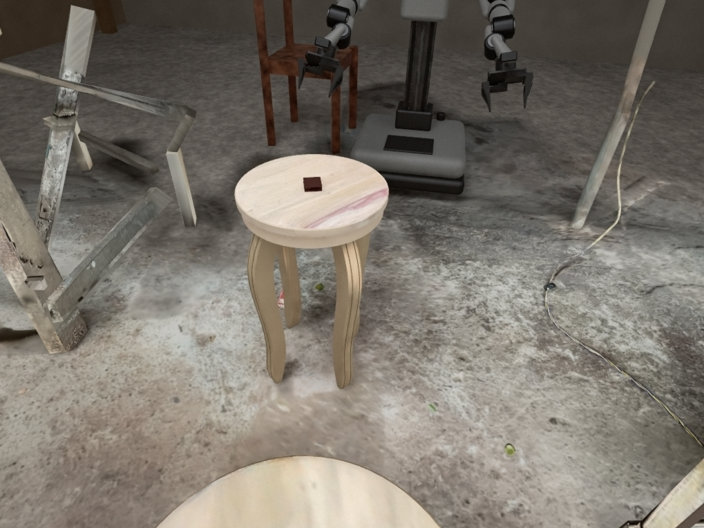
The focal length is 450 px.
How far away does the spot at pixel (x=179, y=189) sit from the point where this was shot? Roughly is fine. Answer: Seen from the camera, the spot at pixel (x=179, y=189) lies at a depth of 1.60 metres.
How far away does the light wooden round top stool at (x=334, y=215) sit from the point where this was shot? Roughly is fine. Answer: Seen from the camera, the light wooden round top stool at (x=334, y=215) lies at a depth of 0.84 metres.
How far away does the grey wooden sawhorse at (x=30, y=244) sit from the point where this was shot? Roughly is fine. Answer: Seen from the camera, the grey wooden sawhorse at (x=30, y=244) lies at a depth of 1.08 metres.
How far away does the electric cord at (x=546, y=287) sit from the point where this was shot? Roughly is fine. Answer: Seen from the camera, the electric cord at (x=546, y=287) lies at a depth of 1.45 metres.
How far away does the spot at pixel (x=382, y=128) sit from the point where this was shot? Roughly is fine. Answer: Seen from the camera, the spot at pixel (x=382, y=128) lies at a depth of 2.00 metres.
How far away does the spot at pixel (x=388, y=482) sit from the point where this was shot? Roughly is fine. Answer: Seen from the camera, the spot at pixel (x=388, y=482) lies at a depth of 0.48 metres.
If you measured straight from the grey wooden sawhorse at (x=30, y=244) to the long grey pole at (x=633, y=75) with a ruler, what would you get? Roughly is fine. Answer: The distance from the grey wooden sawhorse at (x=30, y=244) to the long grey pole at (x=633, y=75) is 1.75 metres.
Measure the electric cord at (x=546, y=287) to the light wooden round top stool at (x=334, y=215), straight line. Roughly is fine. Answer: The electric cord at (x=546, y=287) and the light wooden round top stool at (x=334, y=215) are 0.91 metres apart.
